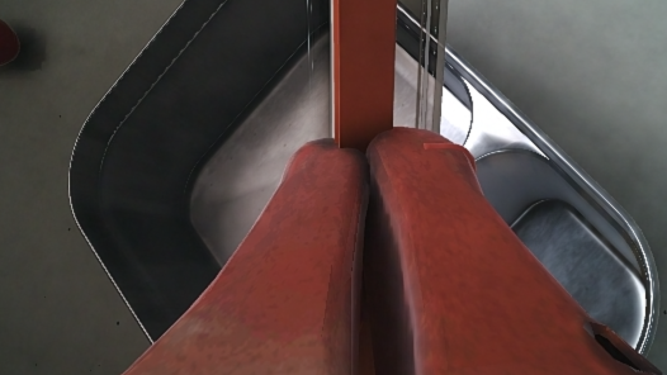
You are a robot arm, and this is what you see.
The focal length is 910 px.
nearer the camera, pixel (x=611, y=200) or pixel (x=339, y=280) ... pixel (x=339, y=280)
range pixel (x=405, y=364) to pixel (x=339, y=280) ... 0.8 cm
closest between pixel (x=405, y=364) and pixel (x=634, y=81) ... pixel (x=405, y=364)
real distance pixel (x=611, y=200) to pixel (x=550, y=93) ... 9.4 cm
